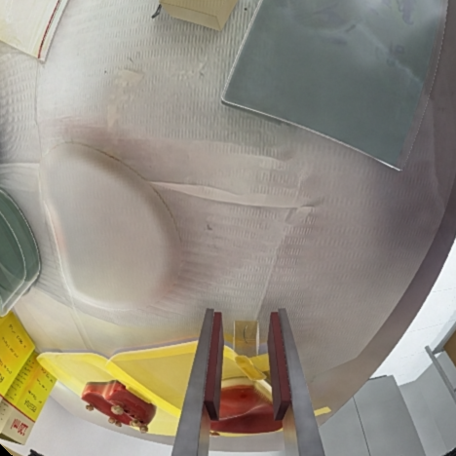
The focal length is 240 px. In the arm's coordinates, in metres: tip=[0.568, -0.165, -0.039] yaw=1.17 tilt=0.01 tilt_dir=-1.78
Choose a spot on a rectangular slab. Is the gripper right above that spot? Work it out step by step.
Rectangular slab: at (381, 8)
Where the gripper would land: (245, 306)
Offset right in the image ≈ 0.050 m
Offset up in the image ≈ 0.134 m
Image right, in the arm's axes = (cos(yaw), sin(yaw)) = (cos(1.17), sin(1.17)) = (0.390, 0.921)
Image up, in the arm's axes = (-sin(yaw), cos(yaw)) = (-0.921, 0.390)
Move = offset right * image right + offset up * image up = 0.050 * (0.390, 0.921) + 0.134 * (-0.921, 0.390) = (-0.104, 0.098) m
Goal = tip + move = (0.568, -0.165) + (-0.104, 0.098) = (0.464, -0.067) m
Length of the move = sqrt((-0.104)^2 + 0.098^2) = 0.143 m
Lined up (within 0.02 m)? 0.143 >= 0.02, so no
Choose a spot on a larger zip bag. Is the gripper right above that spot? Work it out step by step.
Larger zip bag: at (29, 37)
Where the gripper would land: (245, 306)
Offset right in the image ≈ -0.102 m
Offset up in the image ≈ 0.137 m
Image right, in the arm's axes = (cos(yaw), sin(yaw)) = (cos(1.17), sin(1.17)) = (0.390, 0.921)
Image up, in the arm's axes = (-sin(yaw), cos(yaw)) = (-0.921, 0.390)
Move = offset right * image right + offset up * image up = -0.102 * (0.390, 0.921) + 0.137 * (-0.921, 0.390) = (-0.166, -0.041) m
Goal = tip + move = (0.568, -0.165) + (-0.166, -0.041) = (0.402, -0.206) m
Length of the move = sqrt((-0.166)^2 + (-0.041)^2) = 0.171 m
Lined up (within 0.02 m)? 0.171 >= 0.02, so no
